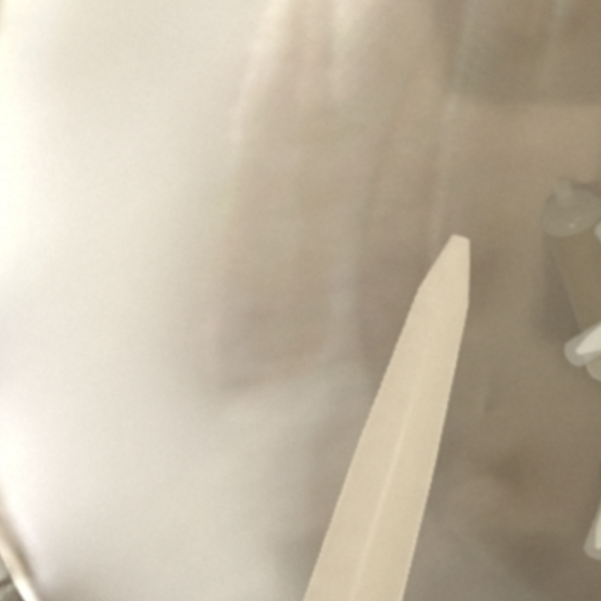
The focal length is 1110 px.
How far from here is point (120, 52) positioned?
180 millimetres

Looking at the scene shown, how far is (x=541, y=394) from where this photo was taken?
289mm

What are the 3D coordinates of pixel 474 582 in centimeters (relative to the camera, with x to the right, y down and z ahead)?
(5.0, 8.1, 31.7)

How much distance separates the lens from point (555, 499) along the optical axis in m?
0.308

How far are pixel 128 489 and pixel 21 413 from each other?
1.61 inches

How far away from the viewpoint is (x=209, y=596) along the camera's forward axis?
276 mm

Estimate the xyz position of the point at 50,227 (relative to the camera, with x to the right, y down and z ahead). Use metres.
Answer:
(-0.044, -0.013, 0.196)

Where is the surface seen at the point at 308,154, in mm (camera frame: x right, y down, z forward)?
(2, -30, 229)

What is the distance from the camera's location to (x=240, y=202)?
0.229 metres

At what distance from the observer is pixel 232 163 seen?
22.1 cm

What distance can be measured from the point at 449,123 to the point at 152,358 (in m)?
0.081

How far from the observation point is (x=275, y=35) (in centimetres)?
20.3

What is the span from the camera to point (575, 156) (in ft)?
0.808

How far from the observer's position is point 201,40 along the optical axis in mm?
191
